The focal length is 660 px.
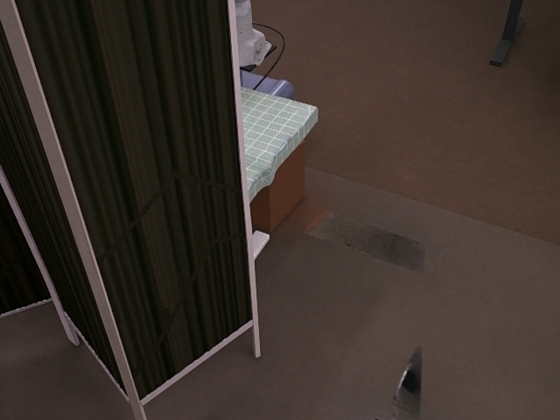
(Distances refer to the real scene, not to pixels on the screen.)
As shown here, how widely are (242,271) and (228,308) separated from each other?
14.9cm

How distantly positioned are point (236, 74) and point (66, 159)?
18.02 inches

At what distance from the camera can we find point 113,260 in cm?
169.2

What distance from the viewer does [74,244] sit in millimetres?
1642

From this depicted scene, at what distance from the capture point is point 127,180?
157.8cm

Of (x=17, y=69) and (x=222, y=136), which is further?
(x=222, y=136)

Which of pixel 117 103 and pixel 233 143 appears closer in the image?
pixel 117 103

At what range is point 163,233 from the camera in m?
1.762

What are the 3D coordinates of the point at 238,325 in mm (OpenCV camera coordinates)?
(-143, 395, 2269)

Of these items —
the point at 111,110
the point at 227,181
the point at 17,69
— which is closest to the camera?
the point at 17,69

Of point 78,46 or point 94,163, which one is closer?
point 78,46

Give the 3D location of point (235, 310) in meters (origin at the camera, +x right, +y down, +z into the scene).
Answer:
(-0.148, 0.334, 2.206)

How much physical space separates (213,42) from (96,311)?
818mm

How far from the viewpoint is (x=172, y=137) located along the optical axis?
5.254 feet

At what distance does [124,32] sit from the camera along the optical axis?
1.355 metres

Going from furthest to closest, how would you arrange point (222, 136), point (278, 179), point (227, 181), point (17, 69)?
point (278, 179) → point (227, 181) → point (222, 136) → point (17, 69)

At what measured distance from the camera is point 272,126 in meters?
2.289

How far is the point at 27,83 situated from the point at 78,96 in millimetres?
108

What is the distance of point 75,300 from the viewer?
2033 mm

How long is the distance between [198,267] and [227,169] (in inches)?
12.97

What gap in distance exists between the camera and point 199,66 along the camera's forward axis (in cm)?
153.6

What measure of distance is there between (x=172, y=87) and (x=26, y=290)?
1167mm

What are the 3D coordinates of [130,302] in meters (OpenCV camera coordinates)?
(-0.412, 0.255, 1.824)
